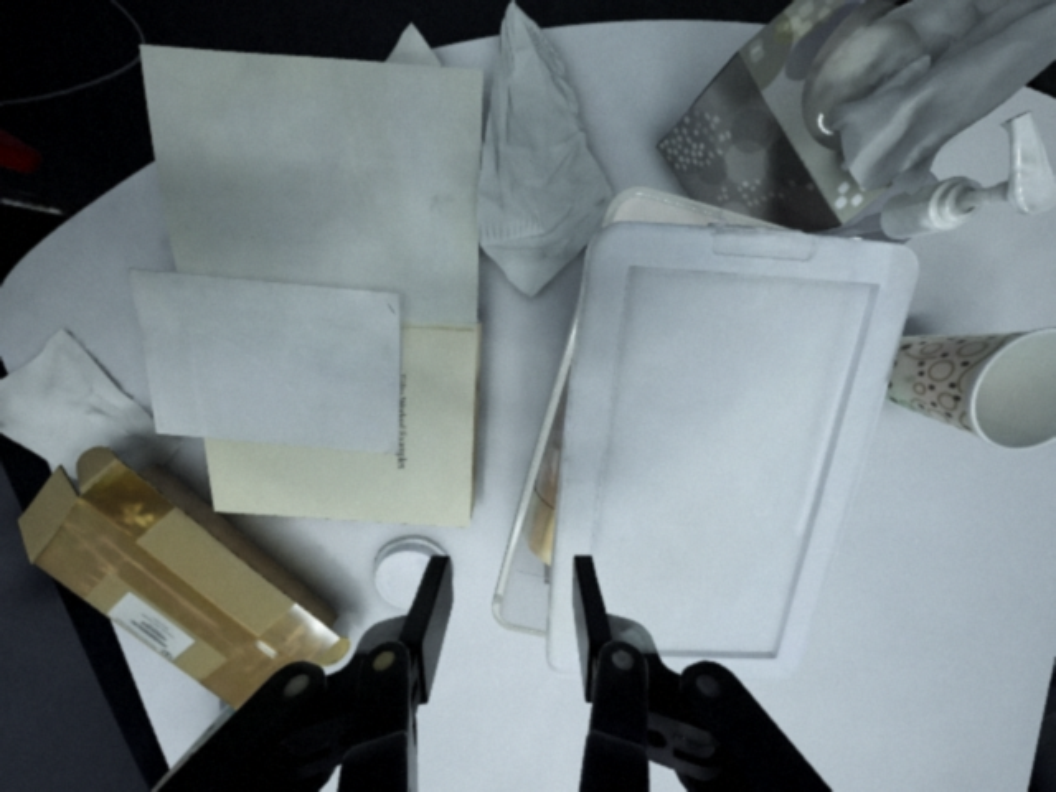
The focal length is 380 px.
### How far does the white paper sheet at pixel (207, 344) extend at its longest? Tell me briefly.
It's about 8.5 inches long.

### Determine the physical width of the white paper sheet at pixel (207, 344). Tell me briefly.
I'd put it at 5.6 inches.

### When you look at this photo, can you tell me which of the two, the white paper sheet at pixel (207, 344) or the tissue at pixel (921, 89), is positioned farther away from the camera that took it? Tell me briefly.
I'd go with the white paper sheet.

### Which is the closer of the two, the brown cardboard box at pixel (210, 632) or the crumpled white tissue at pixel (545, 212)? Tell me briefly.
That's the crumpled white tissue.

